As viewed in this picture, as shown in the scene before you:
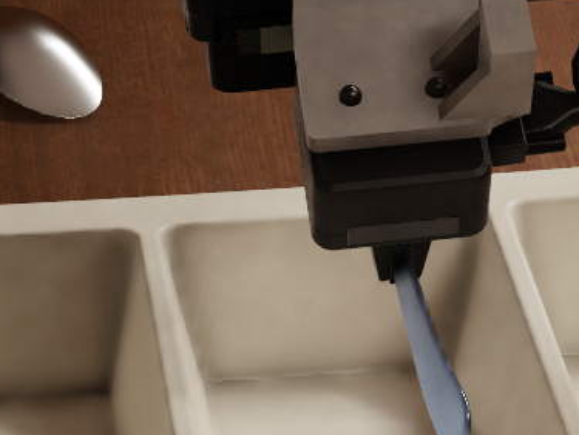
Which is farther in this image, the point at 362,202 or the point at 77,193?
the point at 77,193

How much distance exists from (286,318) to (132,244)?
5.2 centimetres

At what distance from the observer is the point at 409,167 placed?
786 millimetres

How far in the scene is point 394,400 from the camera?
101.7cm

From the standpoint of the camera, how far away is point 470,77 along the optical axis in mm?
780

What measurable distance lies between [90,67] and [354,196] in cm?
41.8

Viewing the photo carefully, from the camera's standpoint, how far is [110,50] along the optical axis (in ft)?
4.015

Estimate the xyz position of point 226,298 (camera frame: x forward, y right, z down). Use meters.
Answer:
(1.020, -0.018, 0.023)

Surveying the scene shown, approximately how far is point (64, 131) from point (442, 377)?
0.353 metres

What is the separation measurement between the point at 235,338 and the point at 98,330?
4.0 centimetres

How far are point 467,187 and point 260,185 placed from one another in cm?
35.2

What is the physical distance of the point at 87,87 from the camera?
1.185 metres

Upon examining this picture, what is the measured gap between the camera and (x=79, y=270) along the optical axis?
1.012 metres

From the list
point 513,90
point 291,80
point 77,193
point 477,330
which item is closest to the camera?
point 513,90

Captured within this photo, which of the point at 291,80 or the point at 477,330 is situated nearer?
the point at 291,80

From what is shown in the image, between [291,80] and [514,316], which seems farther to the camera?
[514,316]

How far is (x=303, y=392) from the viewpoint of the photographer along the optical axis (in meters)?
1.021

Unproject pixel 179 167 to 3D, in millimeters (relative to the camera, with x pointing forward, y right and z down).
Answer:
(1148, -36, -16)

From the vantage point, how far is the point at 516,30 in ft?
2.536

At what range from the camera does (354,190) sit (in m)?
0.784

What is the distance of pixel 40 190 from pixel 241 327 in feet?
0.447

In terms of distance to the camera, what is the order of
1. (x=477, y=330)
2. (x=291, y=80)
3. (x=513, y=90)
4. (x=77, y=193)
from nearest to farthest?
1. (x=513, y=90)
2. (x=291, y=80)
3. (x=477, y=330)
4. (x=77, y=193)

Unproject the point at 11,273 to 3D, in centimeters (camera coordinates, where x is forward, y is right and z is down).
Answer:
(100.9, -8.0, 1.6)
